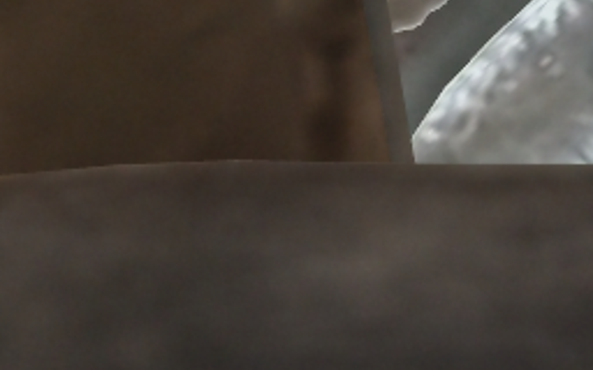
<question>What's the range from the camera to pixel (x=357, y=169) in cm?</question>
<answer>6.6</answer>
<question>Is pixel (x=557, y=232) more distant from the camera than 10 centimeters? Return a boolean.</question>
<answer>False</answer>
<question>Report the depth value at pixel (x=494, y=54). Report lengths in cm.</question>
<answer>42.0</answer>
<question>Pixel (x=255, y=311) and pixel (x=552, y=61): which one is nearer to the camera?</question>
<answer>pixel (x=255, y=311)</answer>
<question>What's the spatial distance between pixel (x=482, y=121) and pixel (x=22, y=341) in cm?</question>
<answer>35.8</answer>
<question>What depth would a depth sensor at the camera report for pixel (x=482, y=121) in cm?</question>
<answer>41.2</answer>
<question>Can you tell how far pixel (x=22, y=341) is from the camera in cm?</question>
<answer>6.1</answer>
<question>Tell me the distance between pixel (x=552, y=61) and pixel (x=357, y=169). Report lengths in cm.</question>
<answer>35.0</answer>
